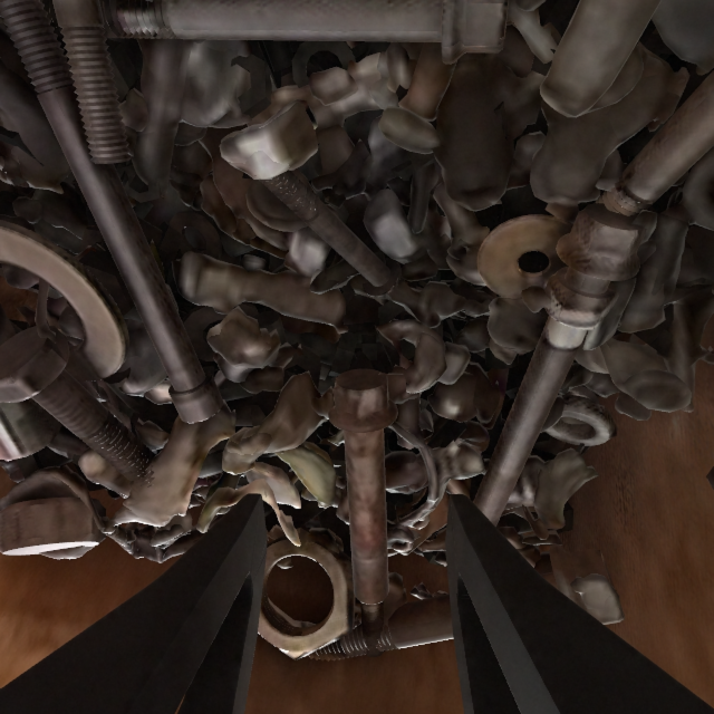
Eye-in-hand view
> Looking at this photo, what's the depth of the rusty flanged bolt at column 368, row 393?
0.137 metres
> Which one's nearer, the large hex plug at column 37, row 527 or the point at column 37, row 0?
the point at column 37, row 0
> Checking: how far is the long dark bolt at column 193, row 399 from the large hex plug at column 37, row 527?
0.056 metres
